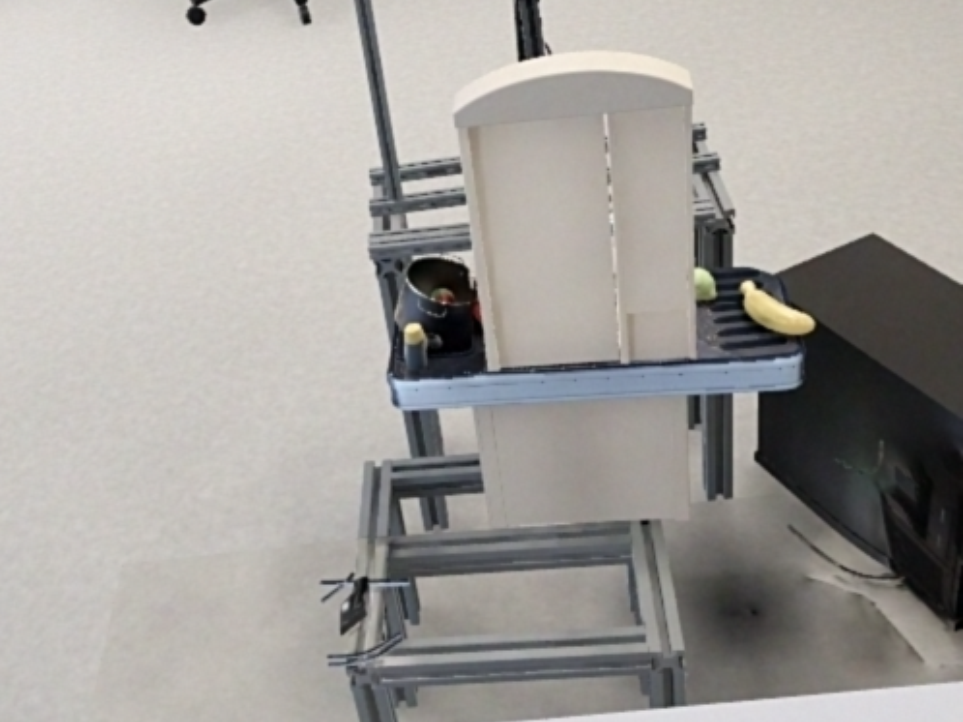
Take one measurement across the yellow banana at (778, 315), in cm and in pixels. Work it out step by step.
Real span: about 8.0 cm
Endpoints: (744, 296), (806, 332)
Span in pixels = sqrt((806 - 744)^2 + (332 - 296)^2) = 72 px
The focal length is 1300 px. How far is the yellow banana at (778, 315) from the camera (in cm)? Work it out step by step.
Depth = focal length * real span / span in pixels = 1300 * 8.0 / 72 = 144.4 cm
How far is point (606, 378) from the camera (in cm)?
144.9
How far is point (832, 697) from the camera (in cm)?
76.8
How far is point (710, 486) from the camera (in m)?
1.969
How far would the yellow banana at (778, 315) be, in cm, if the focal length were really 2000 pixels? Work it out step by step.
Depth = focal length * real span / span in pixels = 2000 * 8.0 / 72 = 222.2 cm
